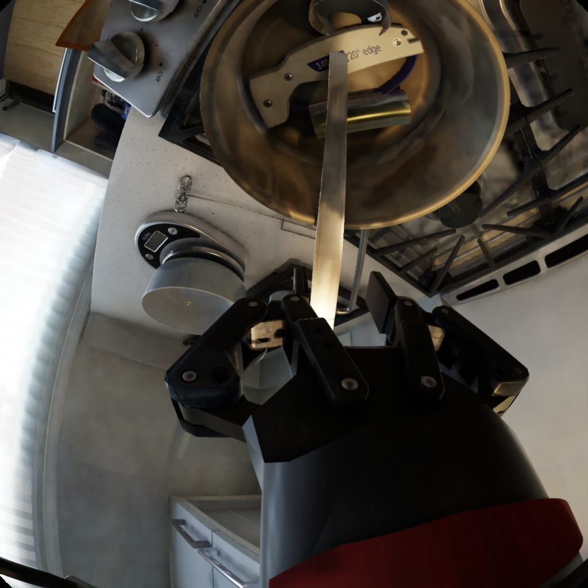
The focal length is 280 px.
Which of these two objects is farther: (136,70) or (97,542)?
(97,542)

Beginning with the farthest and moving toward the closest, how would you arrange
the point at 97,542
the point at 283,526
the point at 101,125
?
the point at 101,125
the point at 97,542
the point at 283,526

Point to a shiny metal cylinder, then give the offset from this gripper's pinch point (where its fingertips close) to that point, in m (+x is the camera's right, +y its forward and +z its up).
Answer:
(386, 105), offset (0.045, 0.001, 0.138)

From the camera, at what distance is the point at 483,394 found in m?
0.086

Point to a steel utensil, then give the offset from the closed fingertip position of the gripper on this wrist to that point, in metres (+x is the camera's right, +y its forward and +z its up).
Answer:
(336, 138), offset (0.003, -0.006, 0.098)

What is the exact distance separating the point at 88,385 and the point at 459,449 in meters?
0.889

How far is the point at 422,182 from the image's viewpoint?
183 millimetres

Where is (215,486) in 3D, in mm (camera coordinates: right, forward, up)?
(-255, 742, -625)

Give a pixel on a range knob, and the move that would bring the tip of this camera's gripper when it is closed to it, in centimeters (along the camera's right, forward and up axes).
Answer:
(116, 61), offset (-17.9, -2.6, 19.2)

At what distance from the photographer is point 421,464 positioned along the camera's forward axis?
3.6 centimetres

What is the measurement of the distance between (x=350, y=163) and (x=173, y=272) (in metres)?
0.276

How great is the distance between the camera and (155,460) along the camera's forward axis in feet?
2.180

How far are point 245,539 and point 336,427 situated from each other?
0.631 meters

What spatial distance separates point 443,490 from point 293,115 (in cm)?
25.7

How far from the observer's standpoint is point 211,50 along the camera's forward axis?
90mm

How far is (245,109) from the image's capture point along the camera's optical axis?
0.180m

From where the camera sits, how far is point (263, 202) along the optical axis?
17.7 centimetres

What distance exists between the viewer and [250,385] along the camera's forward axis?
0.969 m

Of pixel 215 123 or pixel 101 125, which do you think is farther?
pixel 101 125

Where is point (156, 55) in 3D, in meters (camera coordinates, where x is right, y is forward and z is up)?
(-0.123, 0.165, 0.214)

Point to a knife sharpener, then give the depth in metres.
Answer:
[276, 96], 0.180 metres
